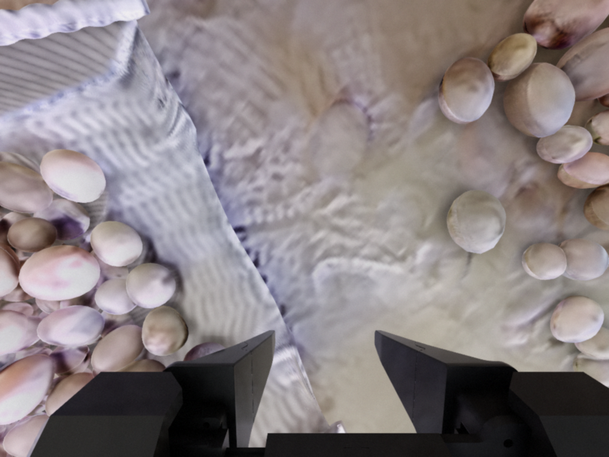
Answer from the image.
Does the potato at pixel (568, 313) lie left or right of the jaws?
right
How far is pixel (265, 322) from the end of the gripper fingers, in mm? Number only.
66
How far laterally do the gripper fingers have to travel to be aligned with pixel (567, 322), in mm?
right 245
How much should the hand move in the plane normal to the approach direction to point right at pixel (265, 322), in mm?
left 47, down 14
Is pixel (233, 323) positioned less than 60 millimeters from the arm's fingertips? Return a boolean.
False
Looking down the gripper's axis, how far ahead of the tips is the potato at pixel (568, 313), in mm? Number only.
78
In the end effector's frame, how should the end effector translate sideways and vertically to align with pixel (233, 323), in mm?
left 79, down 24
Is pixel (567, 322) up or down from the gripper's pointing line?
down
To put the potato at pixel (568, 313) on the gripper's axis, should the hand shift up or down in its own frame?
down
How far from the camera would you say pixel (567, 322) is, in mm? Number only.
246
